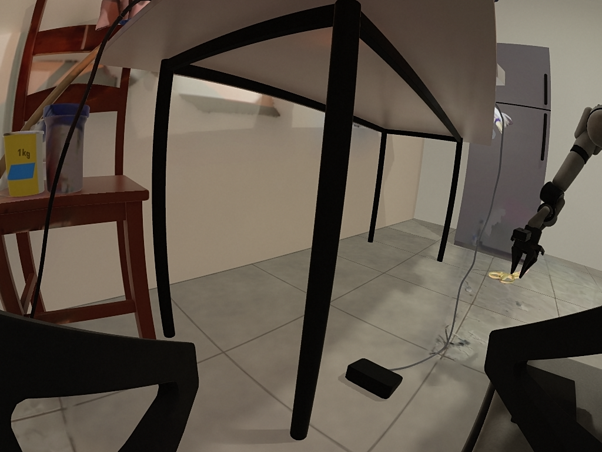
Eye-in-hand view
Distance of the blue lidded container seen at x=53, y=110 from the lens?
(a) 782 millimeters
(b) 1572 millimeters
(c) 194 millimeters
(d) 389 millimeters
d
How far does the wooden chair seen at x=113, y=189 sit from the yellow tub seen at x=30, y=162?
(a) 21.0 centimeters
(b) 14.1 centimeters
a
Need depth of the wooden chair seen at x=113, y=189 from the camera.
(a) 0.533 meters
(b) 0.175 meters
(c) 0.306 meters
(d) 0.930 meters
a
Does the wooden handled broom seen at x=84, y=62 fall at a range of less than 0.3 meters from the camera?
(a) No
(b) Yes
a
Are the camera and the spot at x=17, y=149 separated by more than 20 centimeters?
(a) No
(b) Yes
b
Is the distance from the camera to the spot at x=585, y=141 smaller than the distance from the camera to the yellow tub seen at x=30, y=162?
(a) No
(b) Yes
a
